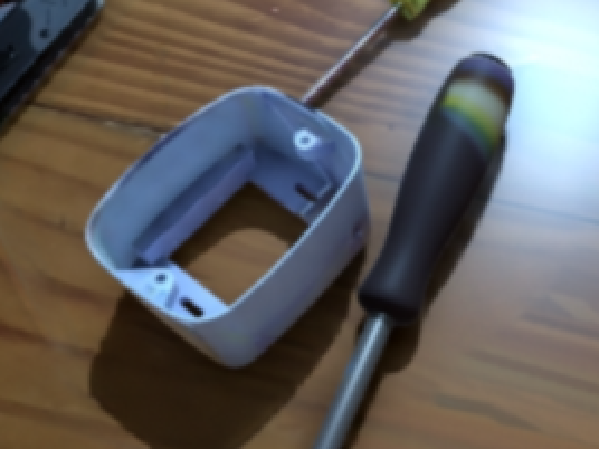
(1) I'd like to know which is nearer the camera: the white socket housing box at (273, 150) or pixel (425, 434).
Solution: pixel (425, 434)
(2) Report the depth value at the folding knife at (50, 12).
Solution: roughly 41.6 cm
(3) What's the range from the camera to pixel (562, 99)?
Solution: roughly 37.4 cm
